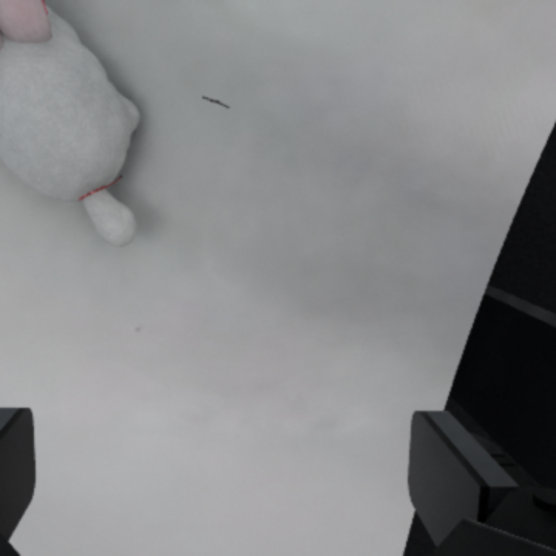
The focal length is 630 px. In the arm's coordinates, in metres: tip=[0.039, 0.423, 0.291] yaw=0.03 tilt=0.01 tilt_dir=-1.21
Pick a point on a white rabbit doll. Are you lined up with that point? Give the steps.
White rabbit doll: at (82, 133)
Spot straight below the gripper: (220, 260)
Error right in the image ≈ -0.076 m
Error up in the image ≈ 0.080 m
Image right, in the arm's axes = (cos(yaw), sin(yaw)) = (cos(0.03), sin(0.03)) = (1.000, 0.030)
Image up, in the arm's axes = (-sin(yaw), cos(yaw)) = (-0.030, 1.000)
Move = error right · image right + error up · image up = -0.076 · (1.000, 0.030) + 0.080 · (-0.030, 1.000) = (-0.078, 0.078) m
Goal = tip + move = (0.039, 0.423) + (-0.078, 0.078) = (-0.039, 0.501) m
Distance to move = √((-0.078)² + 0.078²) = 0.110 m
Lined up (within 0.02 m)? 0.110 ≥ 0.02, so no
